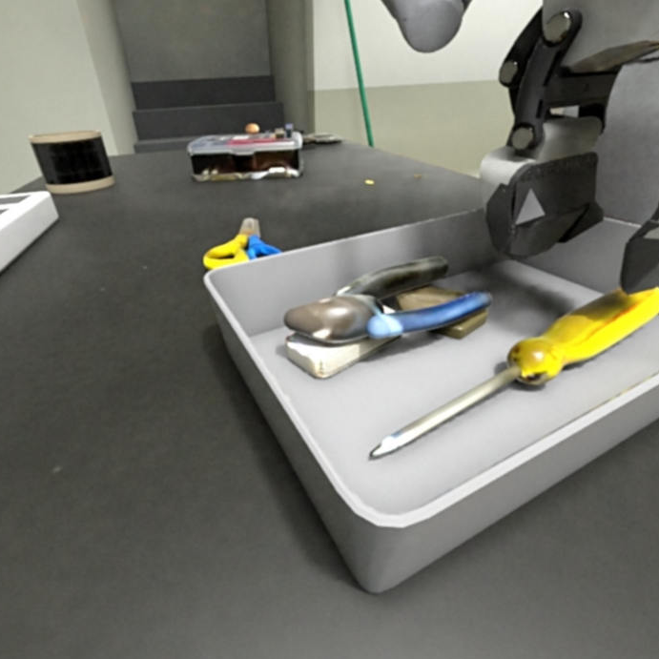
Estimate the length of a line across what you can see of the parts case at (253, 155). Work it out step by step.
True size ≈ 15.5 cm
Edges: (190, 158), (300, 154)
Apparent size = sqrt((300 - 190)^2 + (158 - 154)^2) = 110 px
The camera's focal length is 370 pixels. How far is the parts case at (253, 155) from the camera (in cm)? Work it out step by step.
Distance = focal length * true size / apparent size = 370 * 15.5 / 110 = 52.1 cm
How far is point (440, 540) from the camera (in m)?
0.083
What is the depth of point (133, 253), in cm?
30.2
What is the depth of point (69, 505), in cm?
11.6
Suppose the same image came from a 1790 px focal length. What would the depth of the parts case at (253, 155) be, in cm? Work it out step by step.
Distance = focal length * true size / apparent size = 1790 * 15.5 / 110 = 252.2 cm
